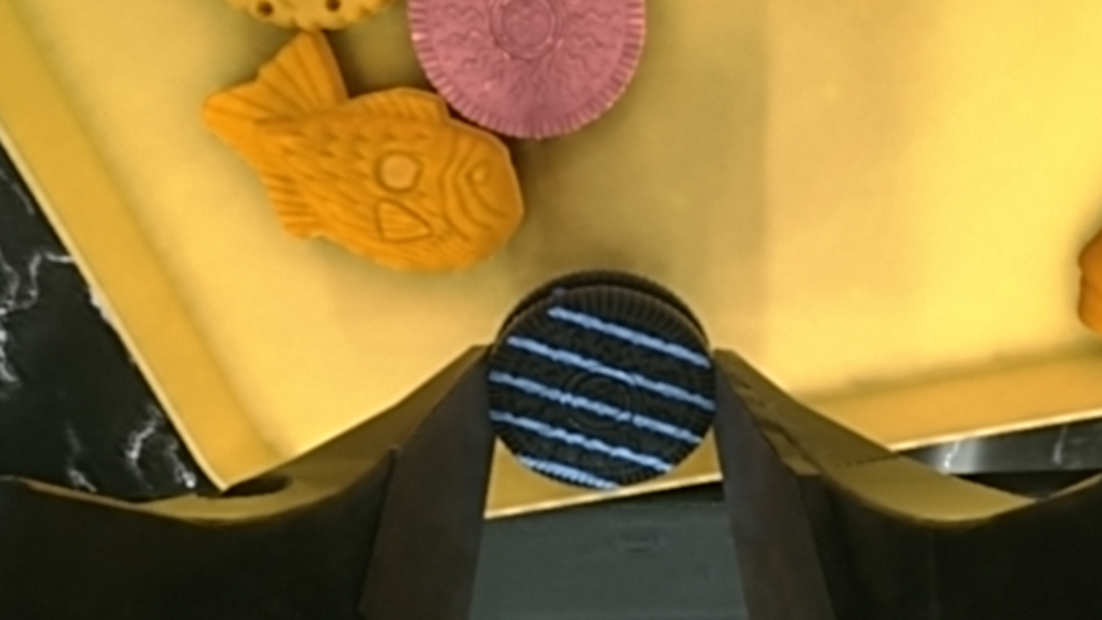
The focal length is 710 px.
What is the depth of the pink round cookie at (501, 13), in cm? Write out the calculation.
Physical size ~ 4.4 cm
Opposite edges: (407, 13), (645, 13)
Apparent size = 645 - 407 = 238 px
Depth = focal length * physical size / apparent size = 710 * 4.4 / 238 = 13.1 cm
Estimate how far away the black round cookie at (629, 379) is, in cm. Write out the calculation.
Physical size ~ 4.4 cm
Opposite edges: (487, 379), (715, 379)
Apparent size = 715 - 487 = 228 px
Depth = focal length * physical size / apparent size = 710 * 4.4 / 228 = 13.7 cm
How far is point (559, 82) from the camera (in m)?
0.138
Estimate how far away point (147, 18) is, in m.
0.143
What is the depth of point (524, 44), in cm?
13.5
